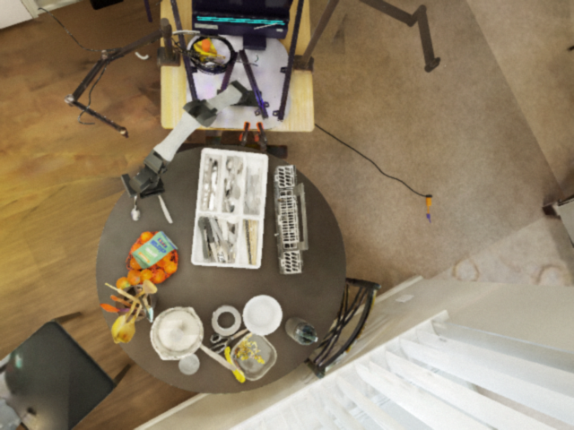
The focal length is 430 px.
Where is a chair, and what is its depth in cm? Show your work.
Location: (40, 367)
Edges: (24, 340), (91, 411)
Apparent span = sqrt((91 - 24)**2 + (411 - 340)**2) = 98 px
Real span ~ 43.9 cm
Distance from the camera = focal length * real span / apparent span = 430 * 43.9 / 98 = 192.6 cm
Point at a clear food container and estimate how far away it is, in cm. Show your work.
Location: (255, 348)
Edges: (238, 370), (268, 341)
Apparent span = sqrt((268 - 238)**2 + (370 - 341)**2) = 42 px
Real span ~ 16.6 cm
Distance from the camera = focal length * real span / apparent span = 430 * 16.6 / 42 = 170.0 cm
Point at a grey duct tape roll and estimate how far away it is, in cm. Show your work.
Location: (231, 330)
Edges: (215, 331), (236, 310)
Apparent span = sqrt((236 - 215)**2 + (331 - 310)**2) = 30 px
Real span ~ 12.0 cm
Distance from the camera = focal length * real span / apparent span = 430 * 12.0 / 30 = 172.0 cm
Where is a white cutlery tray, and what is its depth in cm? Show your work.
Location: (256, 160)
Edges: (196, 205), (264, 211)
Apparent span = sqrt((264 - 196)**2 + (211 - 205)**2) = 68 px
Real span ~ 29.0 cm
Distance from the camera = focal length * real span / apparent span = 430 * 29.0 / 68 = 183.4 cm
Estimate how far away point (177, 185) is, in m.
1.851
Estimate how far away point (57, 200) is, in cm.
244.4
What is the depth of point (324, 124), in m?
2.782
